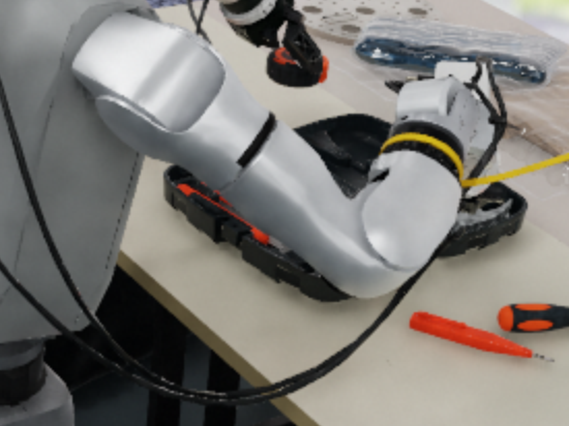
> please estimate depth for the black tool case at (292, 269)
Roughly 4.4 feet.
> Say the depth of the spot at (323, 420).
Roughly 3.9 feet.
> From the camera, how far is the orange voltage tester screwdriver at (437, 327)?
Roughly 4.3 feet.
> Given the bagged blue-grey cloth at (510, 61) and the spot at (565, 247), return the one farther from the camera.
The bagged blue-grey cloth at (510, 61).
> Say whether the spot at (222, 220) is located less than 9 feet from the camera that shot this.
Yes.
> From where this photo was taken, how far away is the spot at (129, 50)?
Roughly 3.4 feet.
